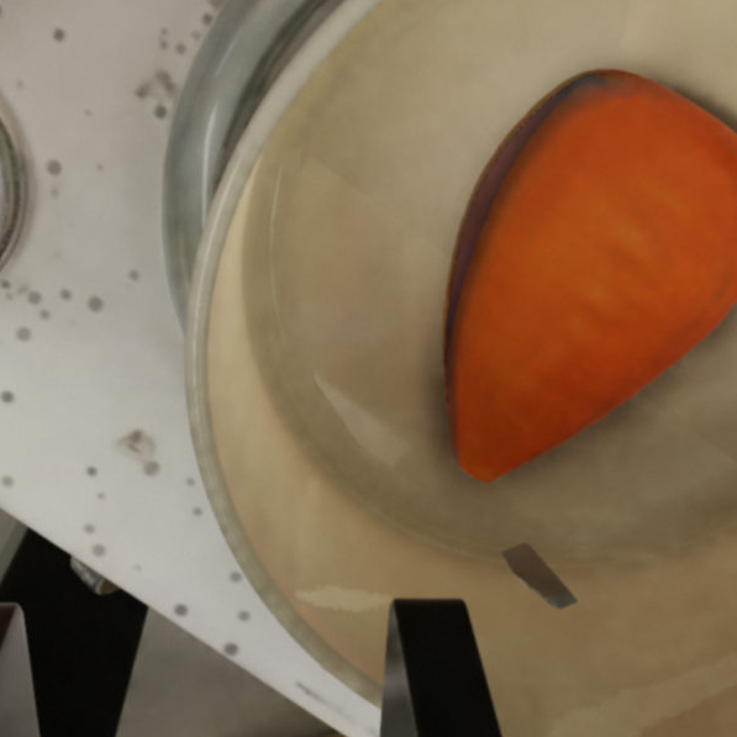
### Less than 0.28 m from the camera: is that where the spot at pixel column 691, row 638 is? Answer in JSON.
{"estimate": true}

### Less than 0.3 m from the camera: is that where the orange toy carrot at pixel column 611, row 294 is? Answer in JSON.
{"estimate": true}

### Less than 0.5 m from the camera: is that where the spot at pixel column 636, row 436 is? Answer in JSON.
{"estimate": true}

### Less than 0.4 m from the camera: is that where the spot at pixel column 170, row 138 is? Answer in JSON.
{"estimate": true}

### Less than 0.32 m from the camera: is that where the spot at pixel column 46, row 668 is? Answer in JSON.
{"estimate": false}

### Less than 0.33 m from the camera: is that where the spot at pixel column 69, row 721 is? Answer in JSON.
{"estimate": false}

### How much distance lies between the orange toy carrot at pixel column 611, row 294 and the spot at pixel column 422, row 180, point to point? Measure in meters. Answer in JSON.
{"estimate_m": 0.037}

